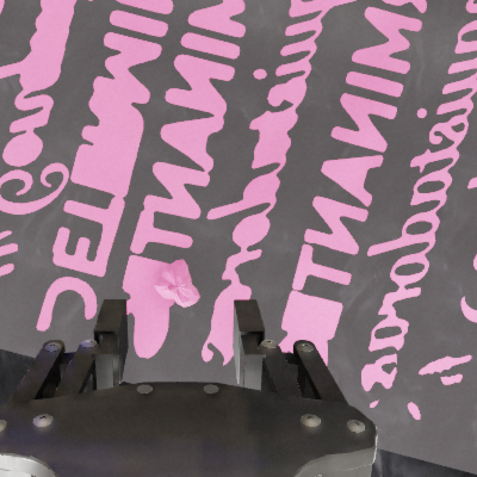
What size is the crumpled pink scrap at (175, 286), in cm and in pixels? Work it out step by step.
Real span ≈ 1.6 cm
Edges: (165, 266), (186, 306)
Span in the image = √((186 − 165)² + (306 − 266)²) = 45 px
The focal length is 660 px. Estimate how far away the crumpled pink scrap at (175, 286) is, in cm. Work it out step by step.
Depth = focal length × real span / span in the image = 660 × 1.6 / 45 = 23.5 cm
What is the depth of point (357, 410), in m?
0.150
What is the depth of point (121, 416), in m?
0.149
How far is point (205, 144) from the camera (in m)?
0.240
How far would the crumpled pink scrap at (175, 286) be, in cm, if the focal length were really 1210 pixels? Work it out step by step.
Depth = focal length × real span / span in the image = 1210 × 1.6 / 45 = 43.0 cm
